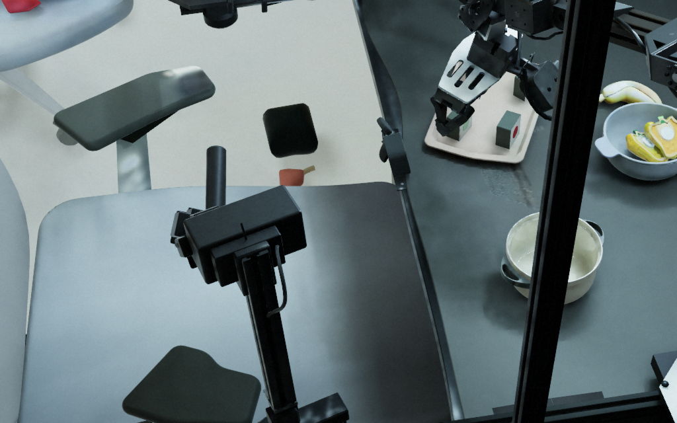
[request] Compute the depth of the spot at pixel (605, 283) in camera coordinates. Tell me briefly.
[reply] Somewhere near 1.35 meters.
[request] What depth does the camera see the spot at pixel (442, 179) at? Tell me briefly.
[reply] 1.49 meters from the camera.
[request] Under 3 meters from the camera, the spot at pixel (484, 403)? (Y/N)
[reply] Y
